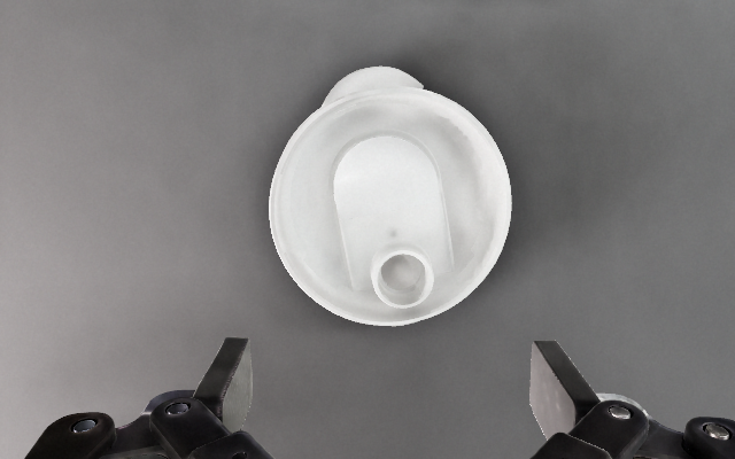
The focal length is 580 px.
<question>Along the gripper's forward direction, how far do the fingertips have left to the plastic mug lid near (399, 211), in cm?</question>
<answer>3.5 cm</answer>
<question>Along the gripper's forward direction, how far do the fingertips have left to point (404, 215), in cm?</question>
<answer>3.5 cm</answer>
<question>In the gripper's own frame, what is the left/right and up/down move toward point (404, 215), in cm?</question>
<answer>right: 0.7 cm; up: 3.6 cm</answer>
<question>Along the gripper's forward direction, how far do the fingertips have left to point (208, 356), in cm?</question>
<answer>4.6 cm</answer>
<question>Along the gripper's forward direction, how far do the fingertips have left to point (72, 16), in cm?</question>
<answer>4.7 cm</answer>
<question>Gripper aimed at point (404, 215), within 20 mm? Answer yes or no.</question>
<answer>no</answer>
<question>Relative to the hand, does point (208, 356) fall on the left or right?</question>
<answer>left</answer>
